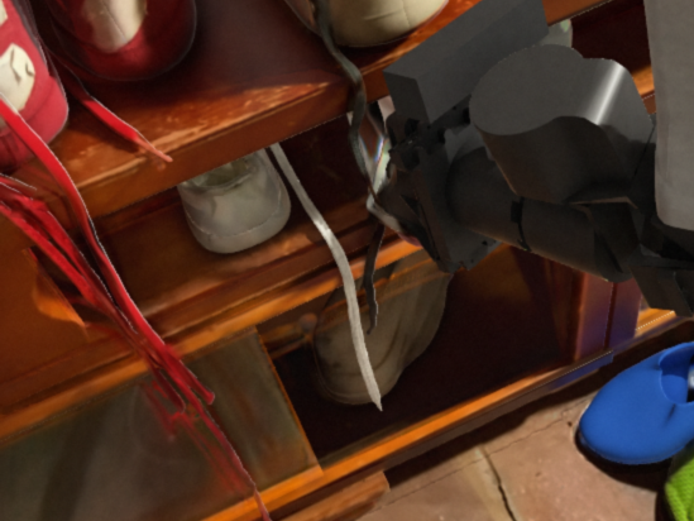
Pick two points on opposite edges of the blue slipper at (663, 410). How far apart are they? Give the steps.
Actual size ≈ 9.5 cm
Edges: (633, 365), (686, 444)
Apparent size = √((686 − 633)² + (444 − 365)²) = 95 px
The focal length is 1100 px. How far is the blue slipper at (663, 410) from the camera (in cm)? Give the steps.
Distance = focal length × actual size / apparent size = 1100 × 9.5 / 95 = 110.0 cm
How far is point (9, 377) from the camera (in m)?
0.690
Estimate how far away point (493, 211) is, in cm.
56.9
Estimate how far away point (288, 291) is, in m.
0.740
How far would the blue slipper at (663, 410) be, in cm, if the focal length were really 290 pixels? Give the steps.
Distance = focal length × actual size / apparent size = 290 × 9.5 / 95 = 29.0 cm
